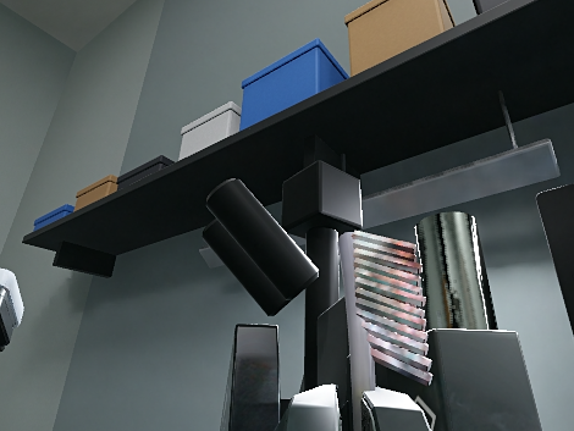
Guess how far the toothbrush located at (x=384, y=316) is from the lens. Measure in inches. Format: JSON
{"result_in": 3.0}

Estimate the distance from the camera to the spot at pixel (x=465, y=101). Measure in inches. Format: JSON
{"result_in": 18.9}

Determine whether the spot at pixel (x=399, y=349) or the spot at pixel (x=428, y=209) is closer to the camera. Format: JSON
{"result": "spot at pixel (x=399, y=349)"}

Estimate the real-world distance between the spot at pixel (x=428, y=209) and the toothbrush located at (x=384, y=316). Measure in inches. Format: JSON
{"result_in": 17.1}

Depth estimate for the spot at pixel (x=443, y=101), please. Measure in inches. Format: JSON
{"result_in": 19.0}

